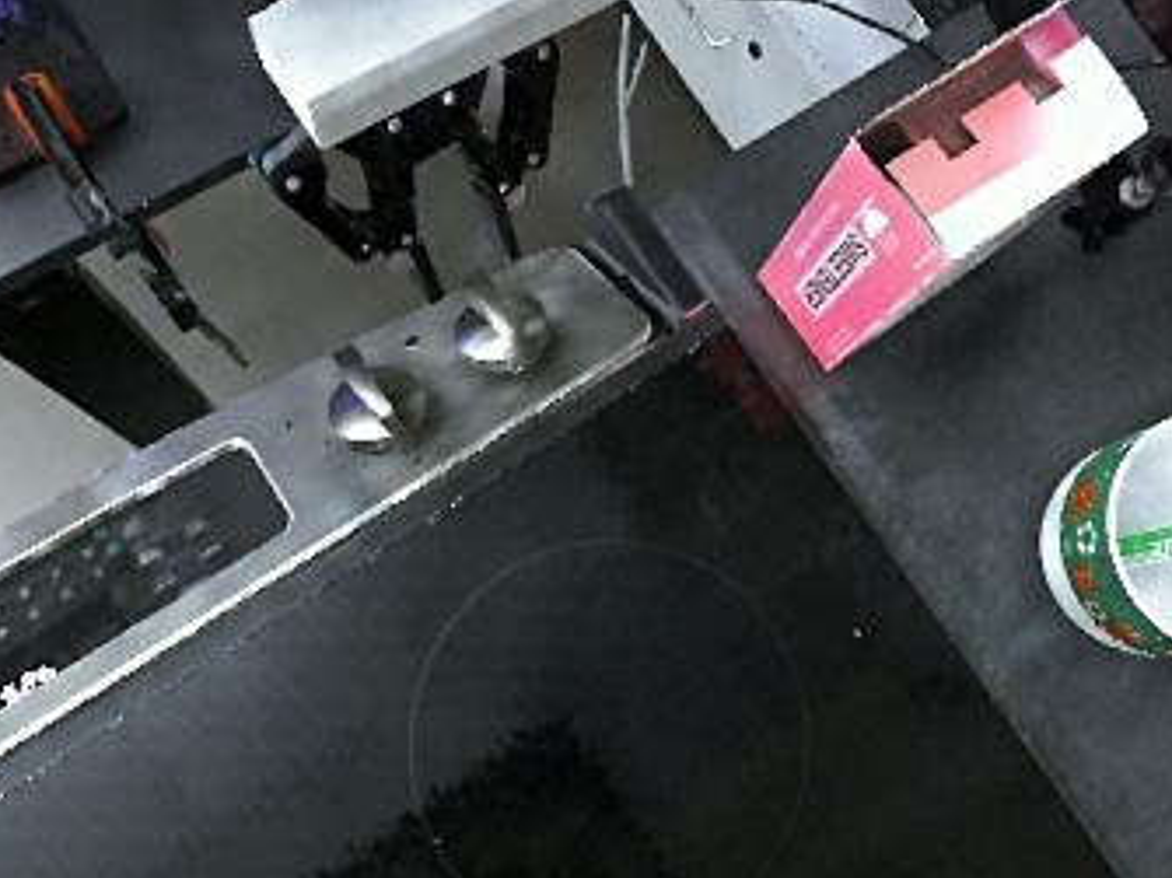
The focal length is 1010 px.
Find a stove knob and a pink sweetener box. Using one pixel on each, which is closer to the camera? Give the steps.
Stove knob: at (505, 323), depth ≈ 51.7 cm
Pink sweetener box: at (876, 236), depth ≈ 45.3 cm
Compare the depths: 45.3 < 51.7
Closer to the camera: pink sweetener box
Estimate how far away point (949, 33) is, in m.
0.610
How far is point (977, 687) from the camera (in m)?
0.549
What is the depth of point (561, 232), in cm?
152.7
